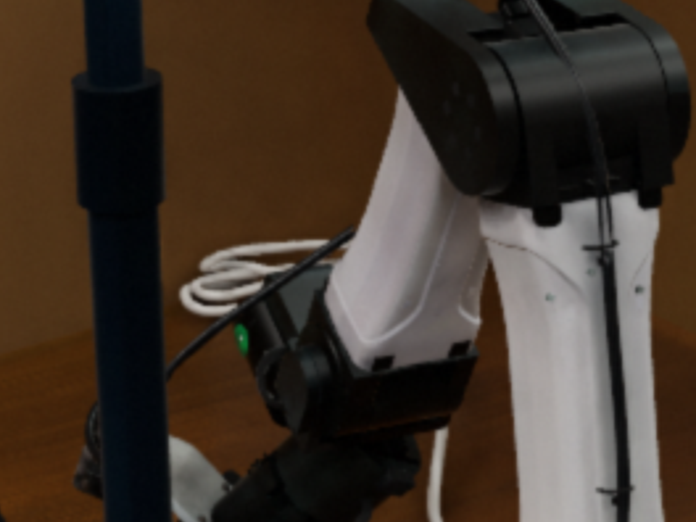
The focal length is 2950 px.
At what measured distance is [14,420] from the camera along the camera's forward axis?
1889 millimetres

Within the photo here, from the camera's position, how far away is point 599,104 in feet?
3.973

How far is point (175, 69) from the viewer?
2.015 metres

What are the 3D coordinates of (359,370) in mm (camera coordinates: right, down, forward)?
(6, 52, 1399)

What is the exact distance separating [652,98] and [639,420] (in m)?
0.135

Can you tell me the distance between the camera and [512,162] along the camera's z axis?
1.201m

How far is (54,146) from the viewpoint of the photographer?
1.967 metres

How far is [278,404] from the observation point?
145.6 cm

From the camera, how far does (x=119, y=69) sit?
97.5 cm

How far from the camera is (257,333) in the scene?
152.7cm

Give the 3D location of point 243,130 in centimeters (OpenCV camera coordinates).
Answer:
(-7.3, -9.1, 206.8)

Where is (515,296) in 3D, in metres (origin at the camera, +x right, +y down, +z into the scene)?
(0.070, 0.015, 1.246)

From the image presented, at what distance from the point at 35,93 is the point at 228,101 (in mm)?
162

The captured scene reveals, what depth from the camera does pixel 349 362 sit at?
1401 millimetres
